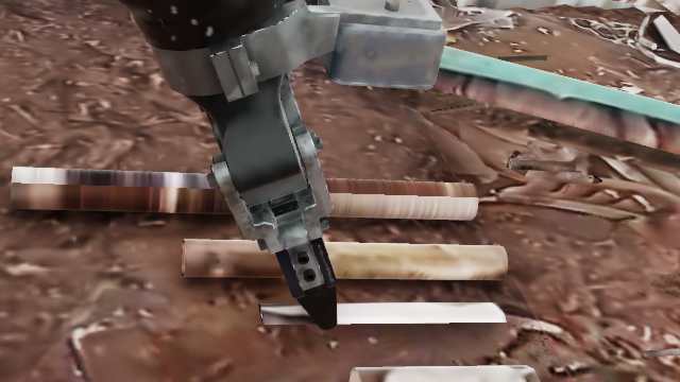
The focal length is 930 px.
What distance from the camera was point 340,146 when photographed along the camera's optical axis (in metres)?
0.597

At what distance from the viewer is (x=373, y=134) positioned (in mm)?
620

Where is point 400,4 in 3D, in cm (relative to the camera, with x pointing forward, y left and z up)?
(33.9, -2.2, 6.8)

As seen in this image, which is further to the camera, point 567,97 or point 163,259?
point 567,97

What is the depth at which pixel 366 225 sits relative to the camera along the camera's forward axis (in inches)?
20.56

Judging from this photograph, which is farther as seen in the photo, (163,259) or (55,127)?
(55,127)

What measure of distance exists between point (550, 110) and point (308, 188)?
312mm

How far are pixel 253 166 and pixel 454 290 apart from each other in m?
0.191

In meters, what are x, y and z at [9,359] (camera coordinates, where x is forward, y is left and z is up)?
(0.389, 0.138, -0.070)

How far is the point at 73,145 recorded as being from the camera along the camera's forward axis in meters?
0.544

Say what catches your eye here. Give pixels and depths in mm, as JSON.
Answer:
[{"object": "reddish-brown rod", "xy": [45, 186], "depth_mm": 471}, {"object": "slim cream rod", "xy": [357, 260], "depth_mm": 466}, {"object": "long narrow strip", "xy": [403, 316], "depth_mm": 434}, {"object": "long thin green pipe", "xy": [527, 83], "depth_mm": 630}]

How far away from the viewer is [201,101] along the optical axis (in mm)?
335

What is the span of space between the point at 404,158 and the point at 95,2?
0.301 meters

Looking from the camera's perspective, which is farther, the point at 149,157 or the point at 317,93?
the point at 317,93

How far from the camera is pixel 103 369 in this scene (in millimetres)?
393

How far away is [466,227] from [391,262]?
0.276 ft

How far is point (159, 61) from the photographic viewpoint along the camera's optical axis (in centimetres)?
33.3

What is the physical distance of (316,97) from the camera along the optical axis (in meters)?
0.654
